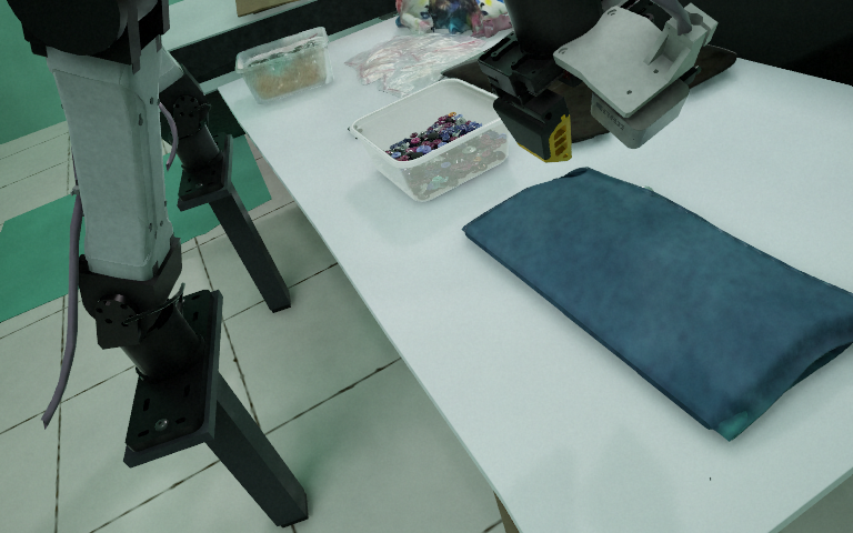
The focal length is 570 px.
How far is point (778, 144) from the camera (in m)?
0.658
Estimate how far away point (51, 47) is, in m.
0.349
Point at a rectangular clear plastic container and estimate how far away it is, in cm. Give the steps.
Position in the image: (287, 77)
Opposite edges: (244, 80), (328, 53)
Size in the image = √((328 - 244)² + (80 - 53)²) = 88 px
Physical size ≈ 17.1 cm
Depth = focal length × physical size / size in the image = 570 × 17.1 / 88 = 110.8 cm
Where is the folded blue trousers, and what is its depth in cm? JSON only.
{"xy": [733, 362], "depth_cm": 42.6}
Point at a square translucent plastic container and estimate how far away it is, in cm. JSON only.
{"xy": [439, 102], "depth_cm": 84.4}
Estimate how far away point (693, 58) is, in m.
0.318
